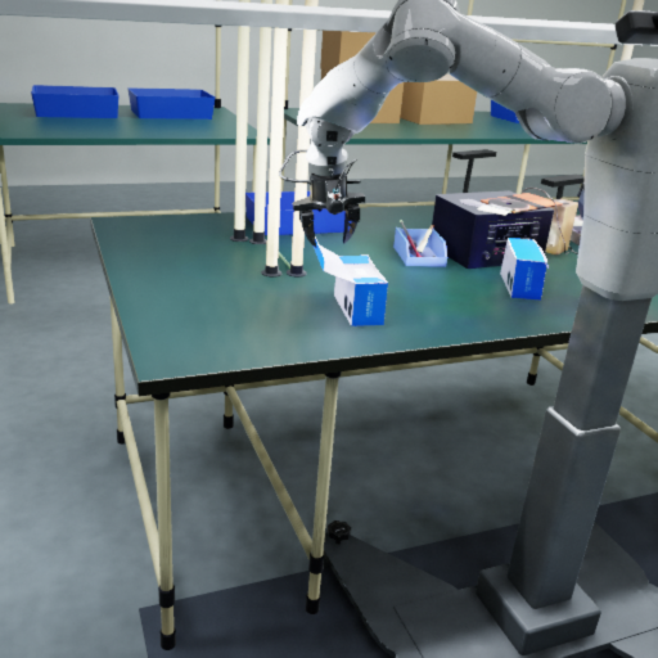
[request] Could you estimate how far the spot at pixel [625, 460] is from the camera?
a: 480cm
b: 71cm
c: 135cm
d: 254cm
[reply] d
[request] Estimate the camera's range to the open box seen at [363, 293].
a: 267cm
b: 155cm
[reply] b
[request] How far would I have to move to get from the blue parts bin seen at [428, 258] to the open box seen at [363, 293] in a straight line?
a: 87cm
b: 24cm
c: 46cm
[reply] c
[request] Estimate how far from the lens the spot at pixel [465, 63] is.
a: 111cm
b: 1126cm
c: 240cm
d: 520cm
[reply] a
